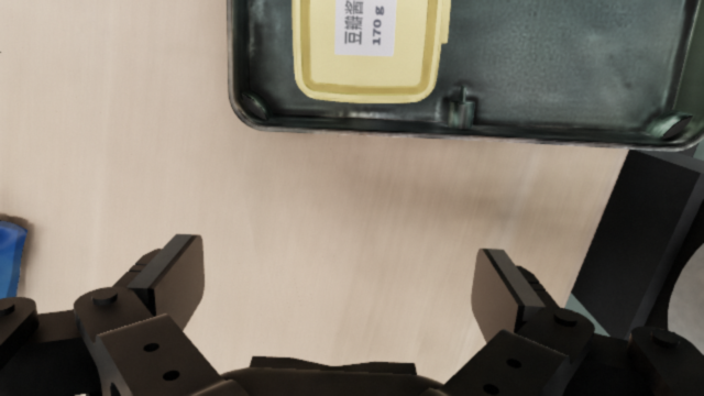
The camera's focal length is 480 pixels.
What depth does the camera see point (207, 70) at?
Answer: Close to 30.3 cm.
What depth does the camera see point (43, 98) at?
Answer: Close to 30.8 cm.
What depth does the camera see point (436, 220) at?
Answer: Close to 33.2 cm.
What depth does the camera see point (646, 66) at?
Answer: Close to 29.6 cm.
